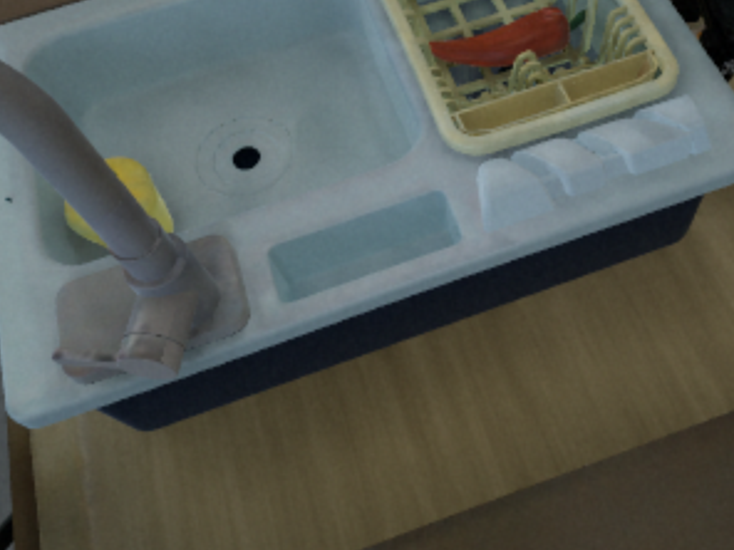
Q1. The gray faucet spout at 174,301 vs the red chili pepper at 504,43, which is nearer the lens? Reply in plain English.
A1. That's the gray faucet spout.

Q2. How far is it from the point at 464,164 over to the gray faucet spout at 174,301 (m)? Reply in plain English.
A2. About 0.155m apart.

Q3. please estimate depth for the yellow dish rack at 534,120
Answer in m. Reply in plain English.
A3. Depth: 0.392m.

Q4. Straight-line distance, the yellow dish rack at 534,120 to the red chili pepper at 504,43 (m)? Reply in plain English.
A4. I get 0.089m.

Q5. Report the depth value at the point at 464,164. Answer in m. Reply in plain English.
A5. It's 0.397m away.

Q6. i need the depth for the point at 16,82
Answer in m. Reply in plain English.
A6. Looks like 0.248m.

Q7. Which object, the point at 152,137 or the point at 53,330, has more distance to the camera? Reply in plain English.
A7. The point at 152,137, it's more distant.

